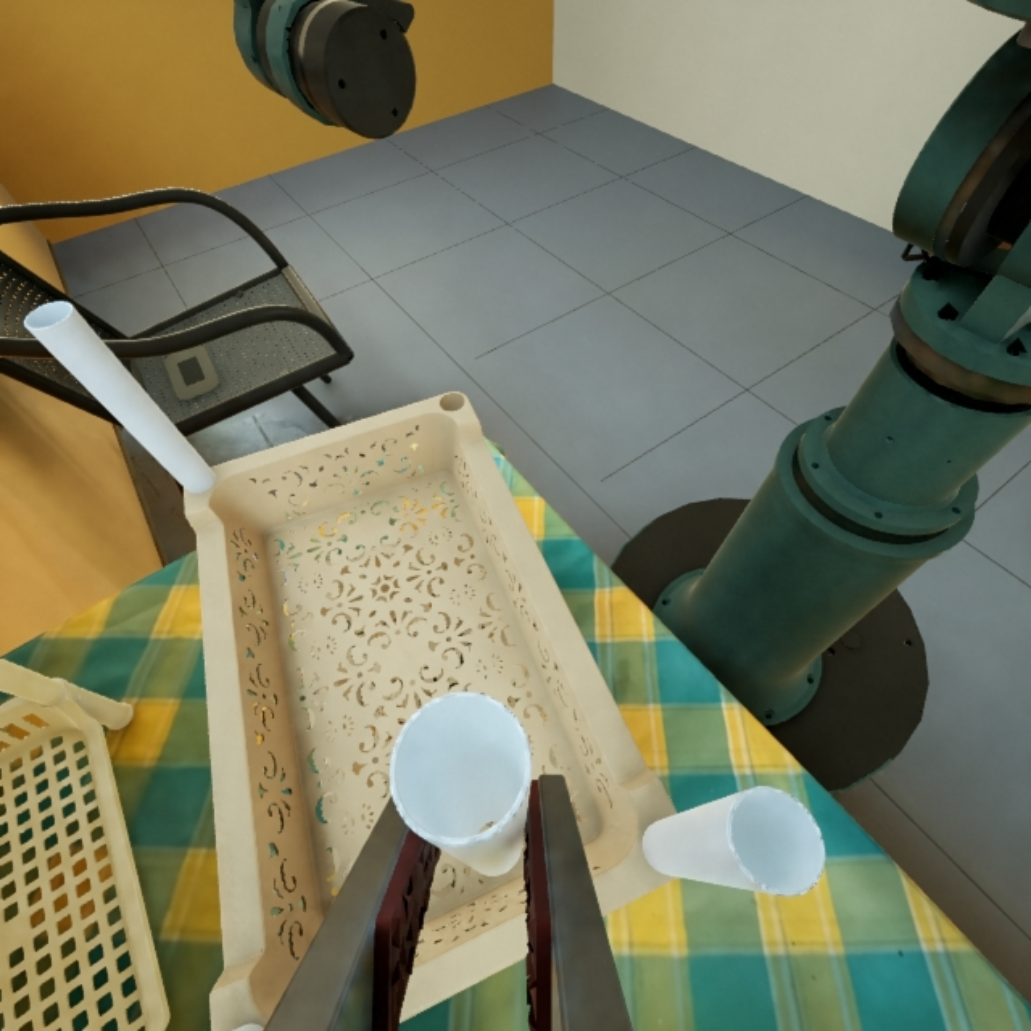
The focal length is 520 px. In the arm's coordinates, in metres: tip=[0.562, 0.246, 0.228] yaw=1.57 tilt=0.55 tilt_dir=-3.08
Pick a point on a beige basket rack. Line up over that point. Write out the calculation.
Beige basket rack: at (572, 688)
Where the gripper would land: (515, 843)
Error right in the picture ≈ 0.028 m
Error up in the picture ≈ 0.058 m
Picture right, in the arm's axes = (cos(yaw), sin(yaw)) = (cos(1.57), sin(1.57)) = (0.001, 1.000)
Picture up, in the arm's axes = (-sin(yaw), cos(yaw)) = (-1.000, 0.001)
Move = error right * picture right + error up * picture up = 0.028 * (0.001, 1.000) + 0.058 * (-1.000, 0.001) = (-0.058, 0.028) m
Target = tip + move = (0.562, 0.246) + (-0.058, 0.028) = (0.504, 0.274) m
Distance to move = sqrt((-0.058)^2 + 0.028^2) = 0.064 m
Lined up before the move (within 0.02 m)? 0.064 >= 0.02, so no
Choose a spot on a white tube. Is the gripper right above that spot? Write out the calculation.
White tube: at (197, 477)
Where the gripper would land: (515, 843)
Error right in the picture ≈ -0.173 m
Error up in the picture ≈ 0.170 m
Picture right, in the arm's axes = (cos(yaw), sin(yaw)) = (cos(1.57), sin(1.57)) = (0.001, 1.000)
Picture up, in the arm's axes = (-sin(yaw), cos(yaw)) = (-1.000, 0.001)
Move = error right * picture right + error up * picture up = -0.173 * (0.001, 1.000) + 0.170 * (-1.000, 0.001) = (-0.170, -0.173) m
Target = tip + move = (0.562, 0.246) + (-0.170, -0.173) = (0.392, 0.073) m
Distance to move = sqrt((-0.170)^2 + (-0.173)^2) = 0.243 m
Lined up (within 0.02 m)? 0.243 >= 0.02, so no
